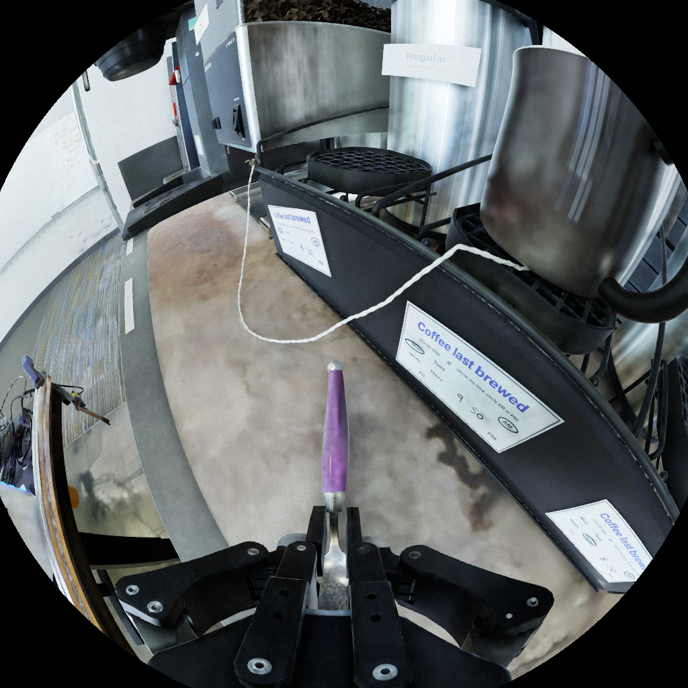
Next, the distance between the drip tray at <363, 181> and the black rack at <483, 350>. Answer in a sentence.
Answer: Measured point to point, the drip tray at <363, 181> and the black rack at <483, 350> are 14.2 centimeters apart.
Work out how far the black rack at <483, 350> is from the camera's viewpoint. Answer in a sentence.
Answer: From where the picture was taken, the black rack at <483, 350> is about 10.4 centimeters away.
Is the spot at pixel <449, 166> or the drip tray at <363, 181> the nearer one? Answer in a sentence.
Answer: The nearer to the camera, of the spot at pixel <449, 166> and the drip tray at <363, 181>, is the drip tray at <363, 181>.
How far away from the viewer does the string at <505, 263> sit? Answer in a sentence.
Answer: From where the picture was taken, the string at <505, 263> is about 8.9 centimeters away.
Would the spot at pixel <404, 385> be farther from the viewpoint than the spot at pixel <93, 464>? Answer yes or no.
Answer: no
